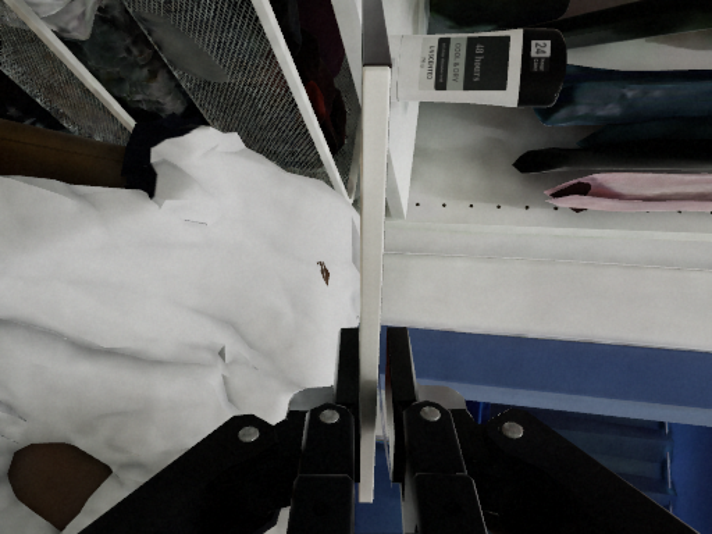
(1) Calculate the distance from the mesh drawer at 50,41 to the pink tie at 588,195.
Solution: Approximately 0.510m.
(2) How far into the scene is the pink tie at 588,195, counting from the camera?
Solution: The camera is 0.546m from the pink tie at 588,195.
(3) Let me know the depth of the mesh drawer at 50,41.
Solution: That's 0.425m.
(4) Of the two, the spot at 230,207 and the spot at 167,103, which one is farther back?
Solution: Probably the spot at 167,103.
(5) Of the spot at 512,150 and the spot at 174,360, is the latter farther from the camera?
Solution: no
